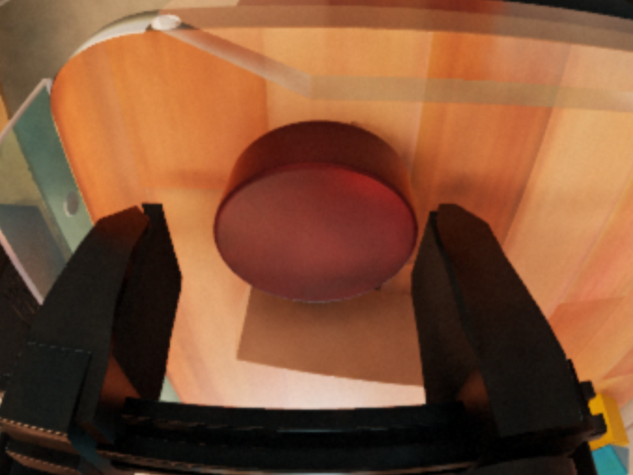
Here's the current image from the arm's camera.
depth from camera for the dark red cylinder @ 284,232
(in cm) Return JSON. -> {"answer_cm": 8.8}
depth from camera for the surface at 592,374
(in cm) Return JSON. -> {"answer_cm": 18.8}
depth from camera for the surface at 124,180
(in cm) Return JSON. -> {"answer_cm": 10.1}
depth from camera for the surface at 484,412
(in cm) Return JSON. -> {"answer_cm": 5.9}
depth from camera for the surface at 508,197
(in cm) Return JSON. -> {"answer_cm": 10.4}
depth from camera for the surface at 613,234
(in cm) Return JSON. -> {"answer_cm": 11.5}
